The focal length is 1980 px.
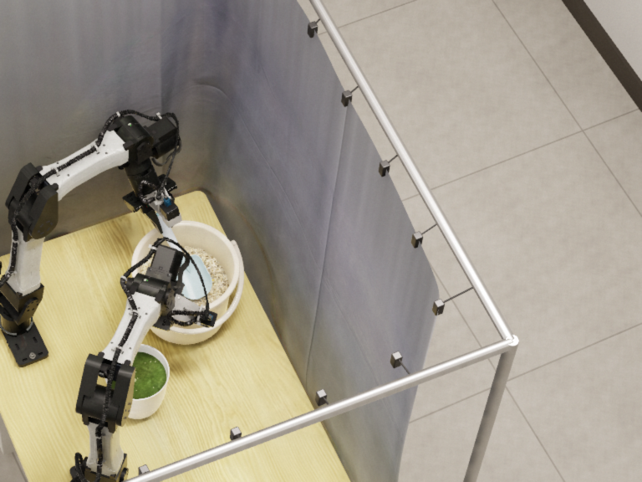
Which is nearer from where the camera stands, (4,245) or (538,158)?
(4,245)

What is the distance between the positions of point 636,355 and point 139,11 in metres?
1.938

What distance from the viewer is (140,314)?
3721 millimetres

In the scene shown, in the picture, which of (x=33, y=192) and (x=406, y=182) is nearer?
(x=33, y=192)

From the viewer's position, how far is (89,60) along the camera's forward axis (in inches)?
150.34

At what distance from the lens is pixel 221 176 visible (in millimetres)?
4312

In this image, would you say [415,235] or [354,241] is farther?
[354,241]

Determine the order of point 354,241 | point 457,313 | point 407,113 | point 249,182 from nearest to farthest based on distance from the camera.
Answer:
point 354,241
point 249,182
point 457,313
point 407,113

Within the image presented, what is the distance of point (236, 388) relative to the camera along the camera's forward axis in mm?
4144

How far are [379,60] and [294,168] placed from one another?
181.2 cm

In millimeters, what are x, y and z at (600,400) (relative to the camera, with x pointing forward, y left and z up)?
(5039, -712, -406)

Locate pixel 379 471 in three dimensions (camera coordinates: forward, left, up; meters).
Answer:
(3.850, -0.113, -0.448)

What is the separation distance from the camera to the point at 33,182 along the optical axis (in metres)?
3.839

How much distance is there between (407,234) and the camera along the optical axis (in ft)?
10.770

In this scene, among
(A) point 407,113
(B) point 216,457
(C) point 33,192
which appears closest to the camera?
(B) point 216,457

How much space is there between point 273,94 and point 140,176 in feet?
1.264

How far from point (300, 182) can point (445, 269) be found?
1466mm

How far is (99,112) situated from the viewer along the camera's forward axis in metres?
3.972

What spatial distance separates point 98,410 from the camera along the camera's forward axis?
364.5 centimetres

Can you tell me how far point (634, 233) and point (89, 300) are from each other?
1733mm

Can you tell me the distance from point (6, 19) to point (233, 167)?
2.399 feet

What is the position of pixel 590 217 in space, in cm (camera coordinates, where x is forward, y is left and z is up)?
(534.4, -72.8, 6.4)

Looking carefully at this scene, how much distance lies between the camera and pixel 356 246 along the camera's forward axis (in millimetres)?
3591
